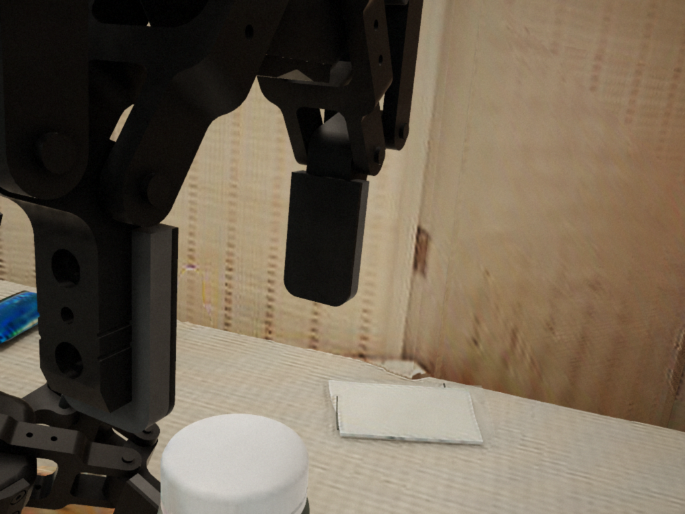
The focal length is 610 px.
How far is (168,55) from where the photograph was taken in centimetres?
9.4

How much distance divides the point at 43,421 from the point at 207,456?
0.15 m

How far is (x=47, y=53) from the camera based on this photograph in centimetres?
7.3

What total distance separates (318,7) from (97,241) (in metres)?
0.07

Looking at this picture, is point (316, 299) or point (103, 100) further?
point (316, 299)

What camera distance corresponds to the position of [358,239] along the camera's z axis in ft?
0.58

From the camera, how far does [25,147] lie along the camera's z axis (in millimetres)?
73

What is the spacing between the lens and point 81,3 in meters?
0.08

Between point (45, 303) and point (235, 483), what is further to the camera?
point (235, 483)

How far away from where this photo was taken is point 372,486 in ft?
1.47

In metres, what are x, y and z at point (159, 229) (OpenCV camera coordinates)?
(-0.030, -0.004, 0.100)

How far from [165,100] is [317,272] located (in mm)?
94

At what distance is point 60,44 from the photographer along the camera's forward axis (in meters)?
0.07

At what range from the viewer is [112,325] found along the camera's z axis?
9.9 centimetres

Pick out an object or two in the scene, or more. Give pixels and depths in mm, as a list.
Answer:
- white folded tissue packet (444, 411): 548 mm

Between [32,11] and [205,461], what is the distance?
11.5 cm

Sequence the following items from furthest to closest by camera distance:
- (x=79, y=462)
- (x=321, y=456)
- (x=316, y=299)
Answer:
(x=321, y=456) > (x=79, y=462) > (x=316, y=299)

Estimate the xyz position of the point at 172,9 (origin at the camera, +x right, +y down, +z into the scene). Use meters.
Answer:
(-0.030, -0.044, 0.107)
